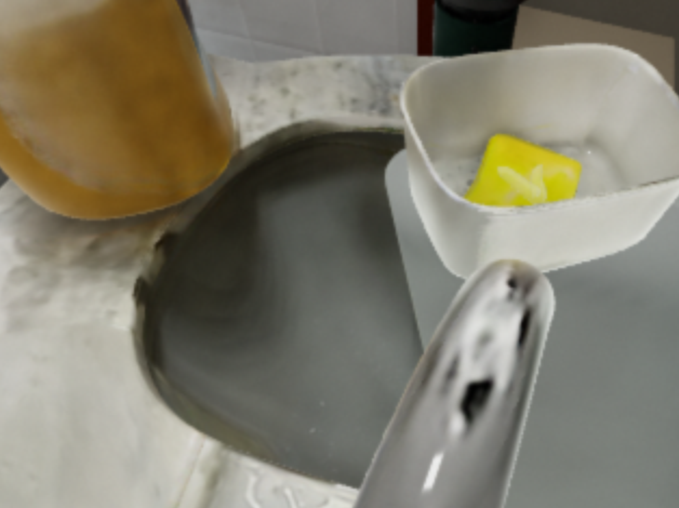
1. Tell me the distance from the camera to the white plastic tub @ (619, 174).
around 35.0 cm
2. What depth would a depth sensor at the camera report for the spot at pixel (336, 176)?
around 49.3 cm
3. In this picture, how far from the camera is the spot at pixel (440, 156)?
around 37.6 cm
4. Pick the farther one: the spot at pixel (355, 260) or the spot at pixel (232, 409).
the spot at pixel (355, 260)
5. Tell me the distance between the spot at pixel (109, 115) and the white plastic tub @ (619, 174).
around 34.5 cm
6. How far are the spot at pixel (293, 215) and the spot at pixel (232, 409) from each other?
around 18.9 cm
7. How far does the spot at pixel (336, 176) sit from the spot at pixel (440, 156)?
around 14.0 cm
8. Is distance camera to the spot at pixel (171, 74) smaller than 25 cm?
no
